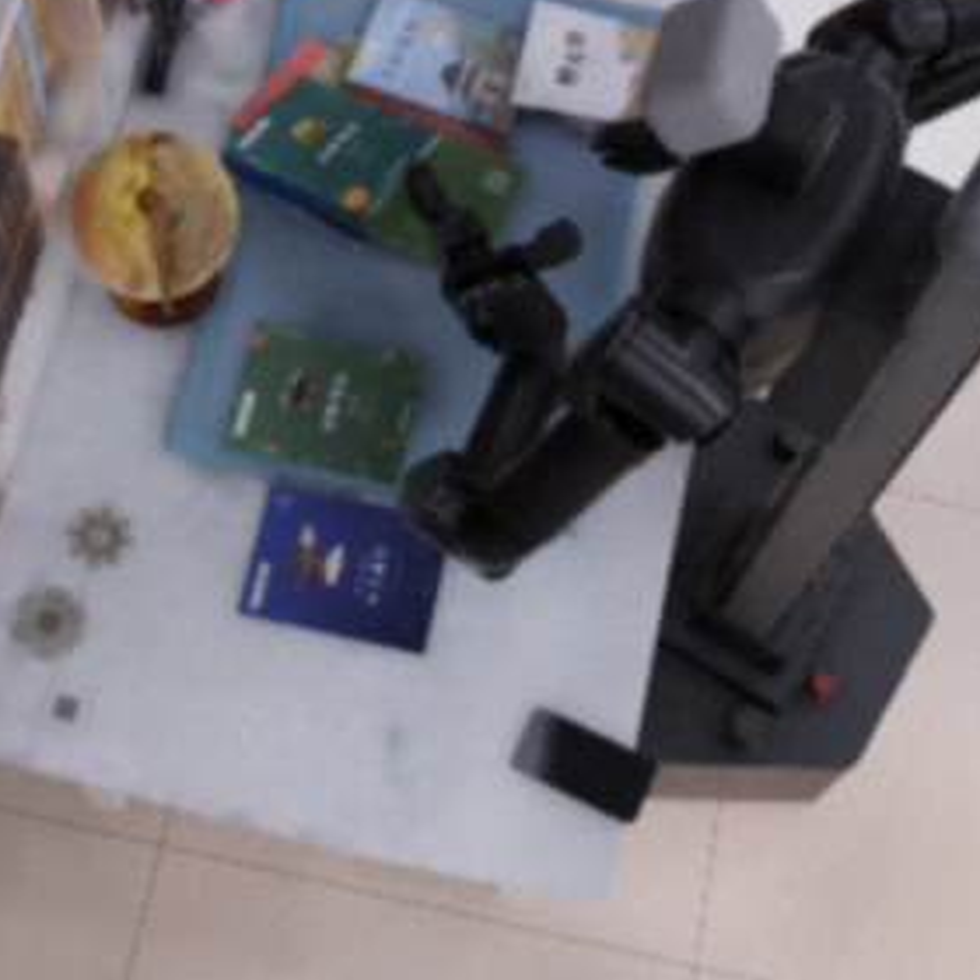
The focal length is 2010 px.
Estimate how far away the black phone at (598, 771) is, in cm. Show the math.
Real span ≈ 15.5 cm
Opposite edges: (521, 734), (646, 795)
Span in pixels = √((646 − 521)² + (795 − 734)²) = 139 px
Depth = focal length × real span / span in pixels = 2010 × 15.5 / 139 = 224.1 cm
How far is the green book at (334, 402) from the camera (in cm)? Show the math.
Real span ≈ 21.8 cm
Opposite edges: (238, 380), (412, 421)
Span in pixels = √((412 − 238)² + (421 − 380)²) = 179 px
Depth = focal length × real span / span in pixels = 2010 × 21.8 / 179 = 244.8 cm
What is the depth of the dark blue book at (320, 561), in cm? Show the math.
Real span ≈ 21.9 cm
Opposite edges: (256, 547), (437, 588)
Span in pixels = √((437 − 256)² + (588 − 547)²) = 186 px
Depth = focal length × real span / span in pixels = 2010 × 21.9 / 186 = 236.7 cm
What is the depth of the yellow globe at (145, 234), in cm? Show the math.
Real span ≈ 19.4 cm
Opposite edges: (101, 279), (219, 161)
Span in pixels = √((219 − 101)² + (279 − 161)²) = 167 px
Depth = focal length × real span / span in pixels = 2010 × 19.4 / 167 = 233.5 cm
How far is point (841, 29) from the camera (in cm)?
202.3
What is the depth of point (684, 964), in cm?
292.7
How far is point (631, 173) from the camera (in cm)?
251.6
